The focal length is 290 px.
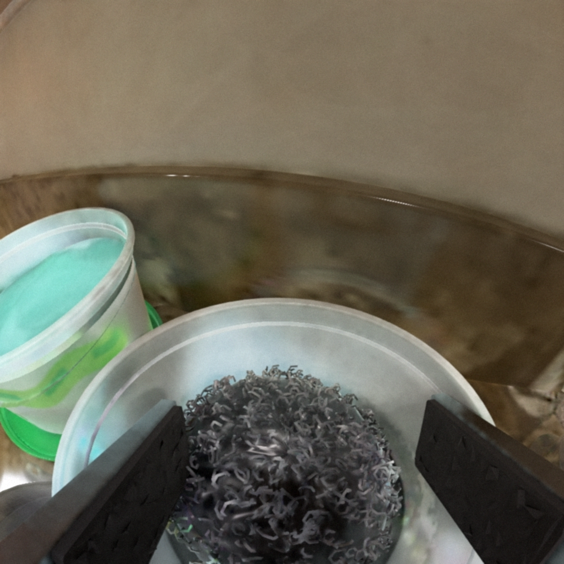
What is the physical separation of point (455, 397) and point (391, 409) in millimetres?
31

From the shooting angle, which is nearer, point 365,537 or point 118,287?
point 365,537

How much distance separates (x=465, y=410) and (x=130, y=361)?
9.1 cm

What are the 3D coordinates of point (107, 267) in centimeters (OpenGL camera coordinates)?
(-8.7, 0.7, -12.4)

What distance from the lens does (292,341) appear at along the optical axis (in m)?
0.102

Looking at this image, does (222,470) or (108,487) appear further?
(222,470)

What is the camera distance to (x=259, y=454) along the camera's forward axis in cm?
6.7

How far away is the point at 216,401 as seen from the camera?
86 millimetres

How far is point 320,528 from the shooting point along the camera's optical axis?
52mm

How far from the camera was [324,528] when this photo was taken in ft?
0.170

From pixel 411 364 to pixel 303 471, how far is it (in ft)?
0.152

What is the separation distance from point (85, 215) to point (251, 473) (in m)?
0.149

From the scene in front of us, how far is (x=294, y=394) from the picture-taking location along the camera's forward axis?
89mm

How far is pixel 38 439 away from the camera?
86mm

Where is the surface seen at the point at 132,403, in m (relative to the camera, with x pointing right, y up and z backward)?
(-0.048, -0.039, -0.077)

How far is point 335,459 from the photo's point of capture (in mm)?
68

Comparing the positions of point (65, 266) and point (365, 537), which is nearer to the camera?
point (365, 537)
